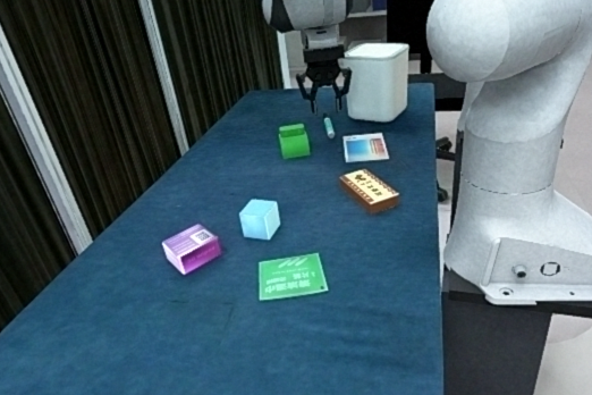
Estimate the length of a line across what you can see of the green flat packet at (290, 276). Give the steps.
Actual span ≈ 9.5 cm
Edges: (259, 281), (322, 272)
Span in pixels = √((322 - 259)² + (281 - 272)²) = 64 px
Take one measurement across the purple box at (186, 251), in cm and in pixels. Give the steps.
Actual span ≈ 8.8 cm
Edges: (169, 260), (217, 236)
Span in pixels = √((217 - 169)² + (260 - 236)²) = 54 px
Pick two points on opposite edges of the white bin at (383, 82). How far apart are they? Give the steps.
Actual span ≈ 20.5 cm
Edges: (375, 43), (375, 121)
Span in pixels = 121 - 43 = 78 px
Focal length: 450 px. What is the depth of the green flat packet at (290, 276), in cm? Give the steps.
Depth = focal length × actual span / span in pixels = 450 × 9.5 / 64 = 66.8 cm
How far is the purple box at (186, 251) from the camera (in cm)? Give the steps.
Depth = focal length × actual span / span in pixels = 450 × 8.8 / 54 = 73.3 cm
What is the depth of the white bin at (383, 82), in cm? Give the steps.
Depth = focal length × actual span / span in pixels = 450 × 20.5 / 78 = 118.3 cm
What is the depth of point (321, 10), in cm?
89.5
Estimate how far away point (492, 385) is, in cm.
69.2
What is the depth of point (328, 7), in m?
0.893
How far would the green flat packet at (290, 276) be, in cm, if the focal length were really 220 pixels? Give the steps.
Depth = focal length × actual span / span in pixels = 220 × 9.5 / 64 = 32.7 cm
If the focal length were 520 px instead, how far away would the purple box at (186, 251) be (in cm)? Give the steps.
Depth = focal length × actual span / span in pixels = 520 × 8.8 / 54 = 84.7 cm
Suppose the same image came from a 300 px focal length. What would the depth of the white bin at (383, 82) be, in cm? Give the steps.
Depth = focal length × actual span / span in pixels = 300 × 20.5 / 78 = 78.8 cm
